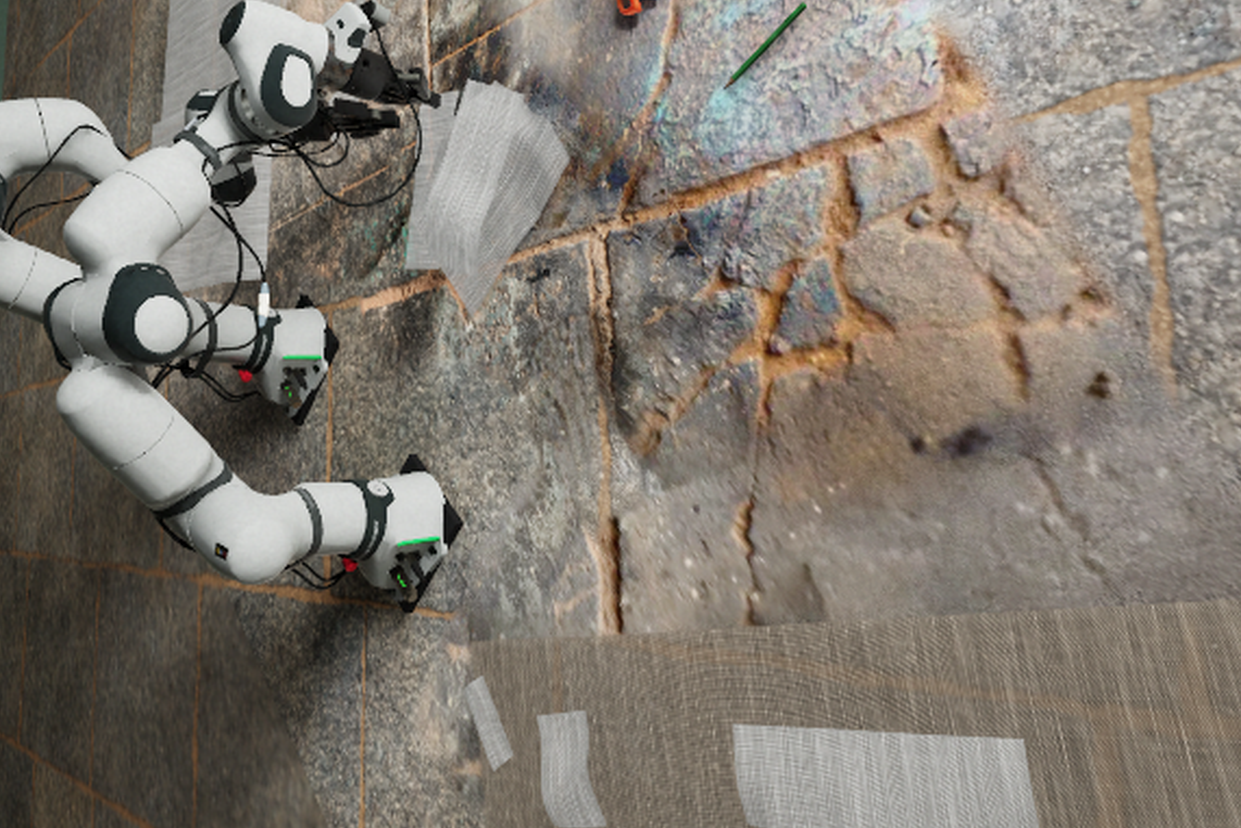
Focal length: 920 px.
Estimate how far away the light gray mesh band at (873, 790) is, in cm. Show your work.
Physical size ≈ 32.1 cm
Endpoints: (736, 780), (1034, 803)
Size in pixels = √((1034 - 736)² + (803 - 780)²) = 299 px
Depth = focal length · physical size / size in pixels = 920 · 32.1 / 299 = 98.8 cm
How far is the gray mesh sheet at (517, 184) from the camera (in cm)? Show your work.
Physical size ≈ 31.6 cm
Endpoints: (458, 297), (549, 124)
Size in pixels = √((549 - 458)² + (297 - 124)²) = 195 px
Depth = focal length · physical size / size in pixels = 920 · 31.6 / 195 = 149.1 cm
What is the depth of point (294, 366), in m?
1.76
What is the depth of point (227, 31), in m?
1.26
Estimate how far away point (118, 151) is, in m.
1.45
